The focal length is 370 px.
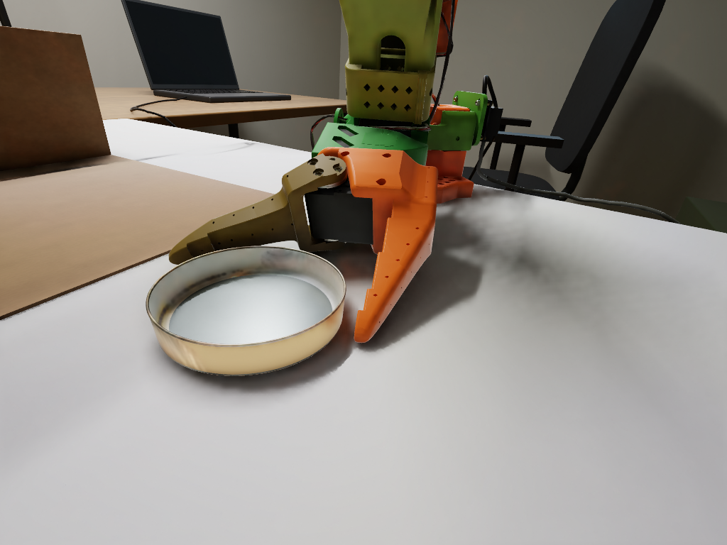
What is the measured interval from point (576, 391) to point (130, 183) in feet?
1.077

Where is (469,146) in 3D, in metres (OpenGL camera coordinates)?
(0.093, 0.111, -0.326)

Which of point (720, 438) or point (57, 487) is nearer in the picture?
point (57, 487)

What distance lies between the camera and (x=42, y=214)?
0.228m

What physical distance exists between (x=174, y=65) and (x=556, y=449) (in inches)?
50.74

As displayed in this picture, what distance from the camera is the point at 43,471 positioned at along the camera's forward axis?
91mm

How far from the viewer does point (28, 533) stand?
0.079 metres

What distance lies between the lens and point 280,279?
0.177 metres

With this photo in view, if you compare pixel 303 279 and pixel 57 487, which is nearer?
pixel 57 487

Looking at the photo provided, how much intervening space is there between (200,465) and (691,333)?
0.649ft

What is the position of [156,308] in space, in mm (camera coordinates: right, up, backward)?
(-79, -14, -142)

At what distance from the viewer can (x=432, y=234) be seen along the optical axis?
171mm

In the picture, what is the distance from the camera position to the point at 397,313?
0.161 m

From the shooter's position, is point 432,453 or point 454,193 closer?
point 432,453

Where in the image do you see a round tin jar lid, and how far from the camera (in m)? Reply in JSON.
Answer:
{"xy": [241, 299], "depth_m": 0.161}

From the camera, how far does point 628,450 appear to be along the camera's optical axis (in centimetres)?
10.7

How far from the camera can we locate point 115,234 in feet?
0.687
